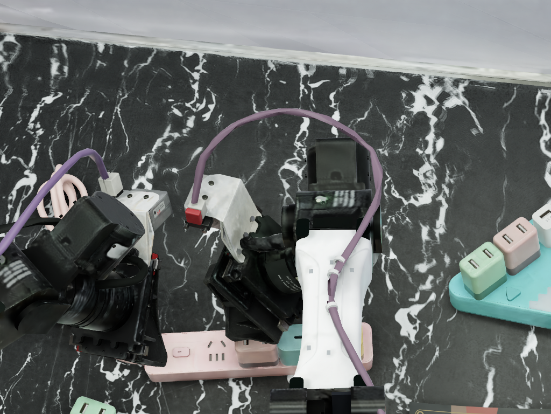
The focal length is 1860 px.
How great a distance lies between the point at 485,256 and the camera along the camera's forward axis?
72.52 inches

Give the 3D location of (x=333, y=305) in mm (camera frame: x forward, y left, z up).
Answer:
(1506, -47, -79)

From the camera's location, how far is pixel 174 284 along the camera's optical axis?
1943 mm

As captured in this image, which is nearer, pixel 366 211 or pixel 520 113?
pixel 366 211

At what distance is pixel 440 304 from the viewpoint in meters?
1.910

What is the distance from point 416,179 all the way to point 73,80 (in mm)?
398

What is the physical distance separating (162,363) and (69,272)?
0.736ft

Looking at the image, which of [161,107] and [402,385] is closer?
[402,385]

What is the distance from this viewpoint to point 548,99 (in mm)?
2004

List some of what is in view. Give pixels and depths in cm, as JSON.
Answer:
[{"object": "pink plug", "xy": [517, 252], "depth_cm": 185.0}, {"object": "green plug", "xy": [480, 281], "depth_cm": 184.3}]

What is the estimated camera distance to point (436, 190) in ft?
6.454

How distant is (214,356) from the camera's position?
187.4cm

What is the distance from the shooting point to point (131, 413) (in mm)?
1884

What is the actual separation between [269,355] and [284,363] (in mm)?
30

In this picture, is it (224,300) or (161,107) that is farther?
(161,107)

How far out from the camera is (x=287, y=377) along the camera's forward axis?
1.888m

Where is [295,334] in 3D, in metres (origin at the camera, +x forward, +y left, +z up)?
(1.832, -0.020, -0.125)

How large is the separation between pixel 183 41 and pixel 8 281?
598 mm
